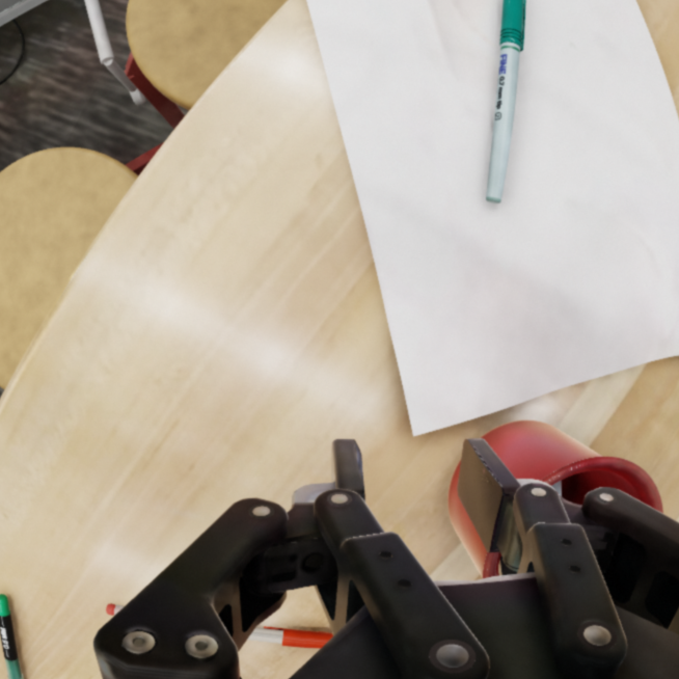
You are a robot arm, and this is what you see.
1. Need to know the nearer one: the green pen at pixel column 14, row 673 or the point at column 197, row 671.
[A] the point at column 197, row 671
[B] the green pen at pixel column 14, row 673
[A] the point at column 197, row 671
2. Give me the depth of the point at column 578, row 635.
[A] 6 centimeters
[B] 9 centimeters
[A] 6 centimeters
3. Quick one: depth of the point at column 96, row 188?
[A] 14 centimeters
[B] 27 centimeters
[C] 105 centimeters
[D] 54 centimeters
[D] 54 centimeters
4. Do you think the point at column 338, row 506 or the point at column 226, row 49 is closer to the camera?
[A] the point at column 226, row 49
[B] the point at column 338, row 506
[B] the point at column 338, row 506
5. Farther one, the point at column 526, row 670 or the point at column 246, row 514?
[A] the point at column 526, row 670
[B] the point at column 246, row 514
[B] the point at column 246, row 514
